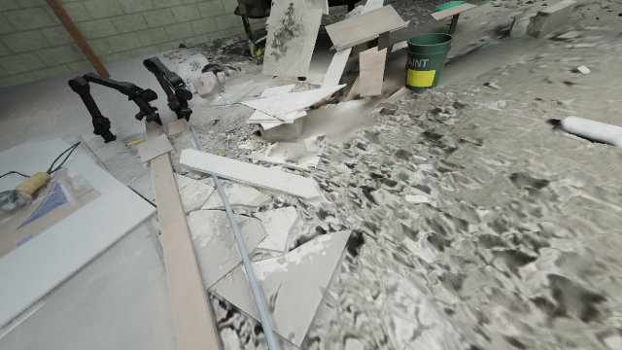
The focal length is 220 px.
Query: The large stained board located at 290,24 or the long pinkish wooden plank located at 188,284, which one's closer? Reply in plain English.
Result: Should be the long pinkish wooden plank.
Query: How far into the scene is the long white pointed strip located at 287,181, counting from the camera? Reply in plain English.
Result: I'd estimate 0.959 metres.
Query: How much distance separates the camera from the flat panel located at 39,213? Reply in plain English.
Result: Close to 1.006 metres.
